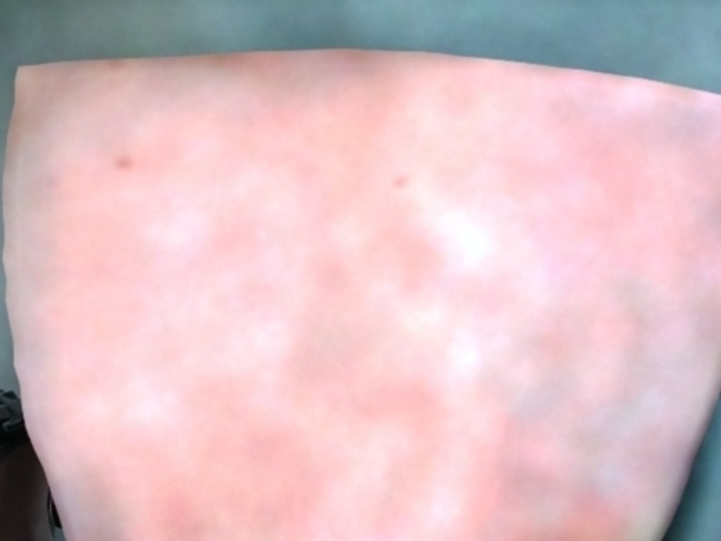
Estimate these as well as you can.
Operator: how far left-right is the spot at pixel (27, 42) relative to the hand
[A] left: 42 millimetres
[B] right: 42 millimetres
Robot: A
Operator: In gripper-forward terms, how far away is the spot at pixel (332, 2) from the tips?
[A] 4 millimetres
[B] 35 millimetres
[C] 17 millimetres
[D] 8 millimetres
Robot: B
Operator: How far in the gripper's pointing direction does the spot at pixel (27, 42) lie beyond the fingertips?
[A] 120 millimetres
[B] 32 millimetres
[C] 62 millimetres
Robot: B
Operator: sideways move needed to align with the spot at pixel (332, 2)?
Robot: left: 15 millimetres
